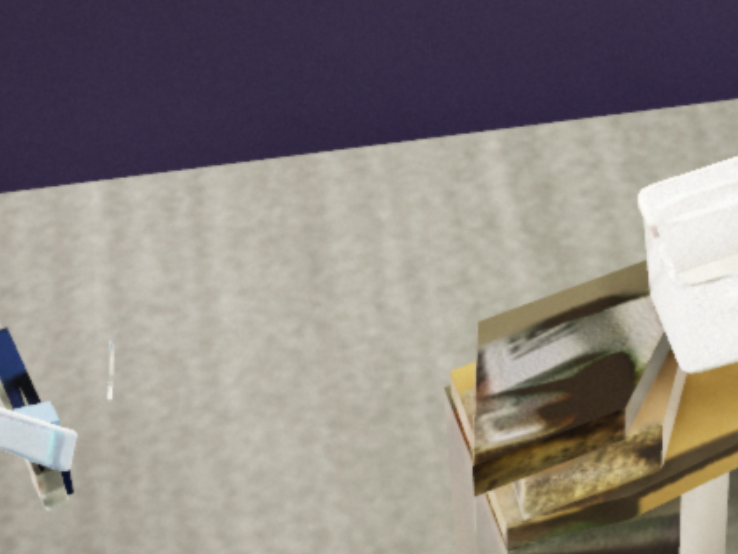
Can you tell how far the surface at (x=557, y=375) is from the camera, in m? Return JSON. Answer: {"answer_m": 2.5}
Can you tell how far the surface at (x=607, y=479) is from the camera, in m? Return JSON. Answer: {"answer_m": 2.5}
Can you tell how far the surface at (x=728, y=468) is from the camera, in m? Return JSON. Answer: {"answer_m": 2.6}
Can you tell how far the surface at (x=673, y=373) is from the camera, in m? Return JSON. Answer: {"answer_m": 2.6}
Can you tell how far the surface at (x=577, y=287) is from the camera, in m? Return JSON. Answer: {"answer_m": 2.6}
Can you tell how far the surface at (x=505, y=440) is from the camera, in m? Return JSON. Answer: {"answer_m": 2.5}
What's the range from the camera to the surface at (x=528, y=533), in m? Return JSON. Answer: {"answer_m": 2.5}
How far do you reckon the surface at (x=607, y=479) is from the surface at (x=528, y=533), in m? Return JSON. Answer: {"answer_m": 0.1}
